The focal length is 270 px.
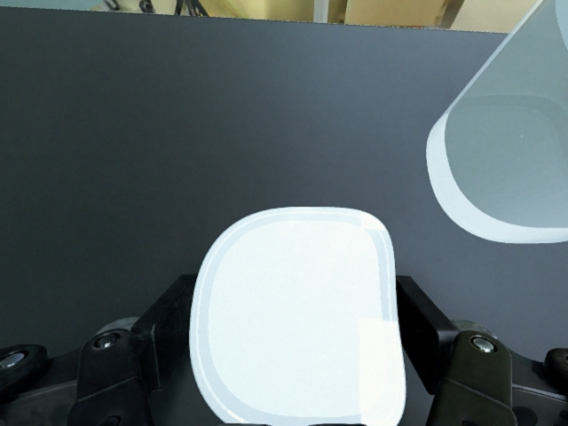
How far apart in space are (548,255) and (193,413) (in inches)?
7.12

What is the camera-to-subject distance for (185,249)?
0.445 feet

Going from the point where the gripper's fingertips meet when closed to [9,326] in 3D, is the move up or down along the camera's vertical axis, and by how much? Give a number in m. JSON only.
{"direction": "down", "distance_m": 0.019}

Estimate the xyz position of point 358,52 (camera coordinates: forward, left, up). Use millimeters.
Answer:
(167, -47, 101)

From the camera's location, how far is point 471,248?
129 millimetres

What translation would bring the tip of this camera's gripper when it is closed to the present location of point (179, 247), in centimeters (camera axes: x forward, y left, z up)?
(1.2, 5.7, 1.5)

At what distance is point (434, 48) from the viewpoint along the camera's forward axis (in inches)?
6.55

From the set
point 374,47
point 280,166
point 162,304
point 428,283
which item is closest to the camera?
point 162,304

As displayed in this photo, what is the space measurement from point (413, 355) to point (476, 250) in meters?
0.07

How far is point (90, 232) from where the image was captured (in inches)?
5.52

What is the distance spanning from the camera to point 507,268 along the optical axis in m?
0.13

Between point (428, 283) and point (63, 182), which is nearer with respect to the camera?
point (428, 283)

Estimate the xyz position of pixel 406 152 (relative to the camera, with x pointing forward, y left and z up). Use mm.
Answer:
(146, -68, 34)

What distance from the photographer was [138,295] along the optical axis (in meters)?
0.13

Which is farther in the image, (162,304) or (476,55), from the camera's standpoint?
(476,55)

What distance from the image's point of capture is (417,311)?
0.09 meters

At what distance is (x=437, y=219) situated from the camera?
5.29 inches

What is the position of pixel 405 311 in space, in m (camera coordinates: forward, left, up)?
(0.095, -0.044, -0.036)

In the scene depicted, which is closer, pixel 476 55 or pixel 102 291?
pixel 102 291

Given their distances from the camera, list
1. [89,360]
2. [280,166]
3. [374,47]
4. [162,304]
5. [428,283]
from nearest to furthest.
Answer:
[89,360]
[162,304]
[428,283]
[280,166]
[374,47]

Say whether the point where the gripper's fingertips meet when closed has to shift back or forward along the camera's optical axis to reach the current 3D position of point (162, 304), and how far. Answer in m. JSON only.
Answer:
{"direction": "back", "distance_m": 0.035}

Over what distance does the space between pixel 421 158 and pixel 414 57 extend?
0.07 m

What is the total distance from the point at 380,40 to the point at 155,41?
5.66 inches

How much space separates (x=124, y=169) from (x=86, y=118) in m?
0.04

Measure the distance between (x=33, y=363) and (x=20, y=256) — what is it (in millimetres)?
104

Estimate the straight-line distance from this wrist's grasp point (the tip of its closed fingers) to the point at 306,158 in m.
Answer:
0.07

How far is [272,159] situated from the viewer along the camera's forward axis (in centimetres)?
14.8
